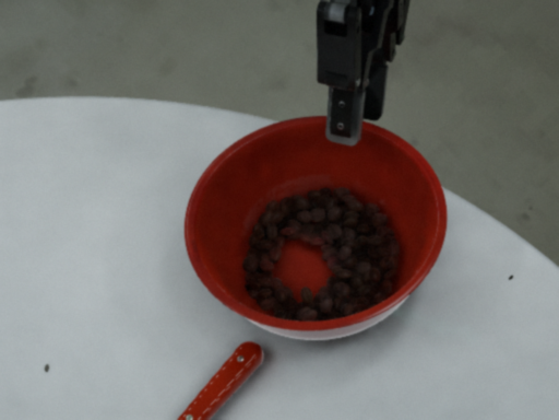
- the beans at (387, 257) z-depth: 4.6 feet
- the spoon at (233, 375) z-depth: 4.5 feet
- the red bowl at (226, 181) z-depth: 4.6 feet
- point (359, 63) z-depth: 4.4 feet
